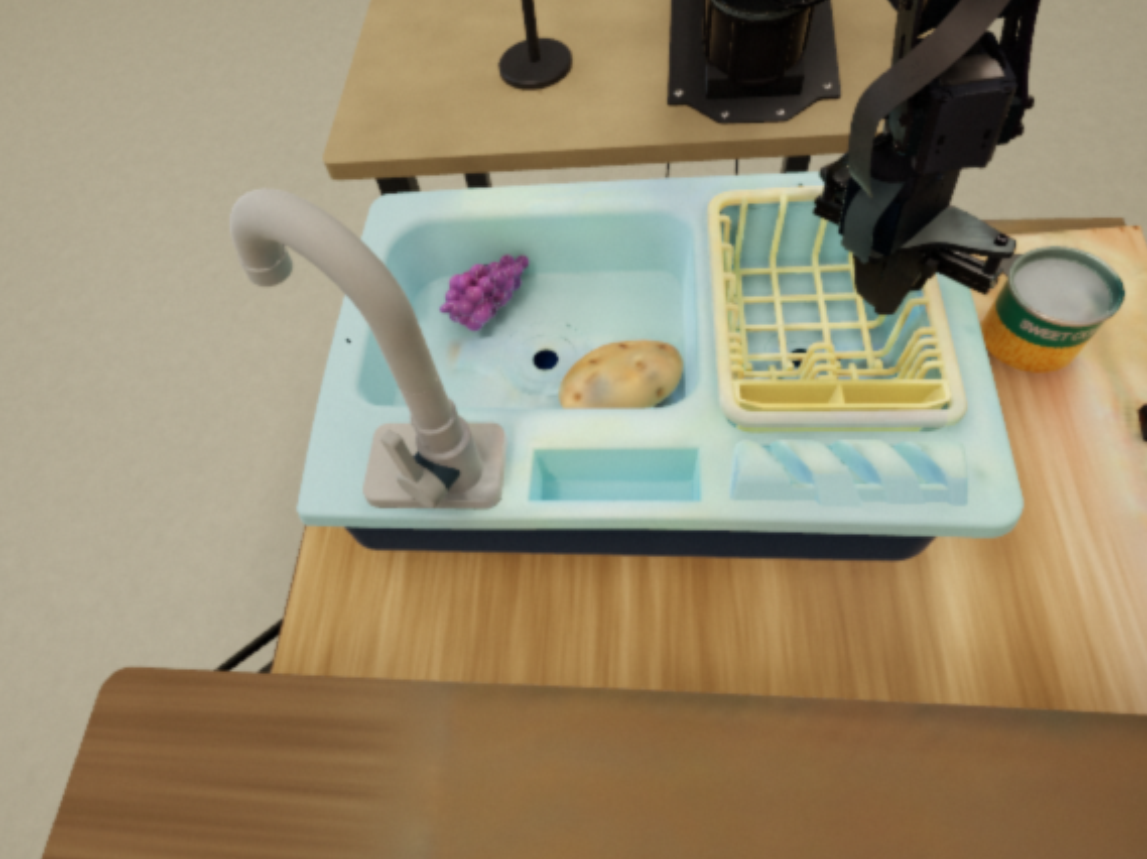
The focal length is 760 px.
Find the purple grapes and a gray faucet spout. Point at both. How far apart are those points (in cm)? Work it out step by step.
Purple grapes: at (482, 303), depth ≈ 52.7 cm
Gray faucet spout: at (265, 224), depth ≈ 28.4 cm
Difference across the image ≈ 7.0 cm
Depth difference = 52.7 - 28.4 = 24.3 cm
Straight-line distance = √(difference across the image² + depth difference²) = √(7.0² + 24.3²) = 25.3 cm
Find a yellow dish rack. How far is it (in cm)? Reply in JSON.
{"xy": [843, 408], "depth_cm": 40.9}
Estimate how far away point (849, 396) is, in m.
0.430
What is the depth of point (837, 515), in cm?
38.6
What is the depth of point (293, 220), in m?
0.278
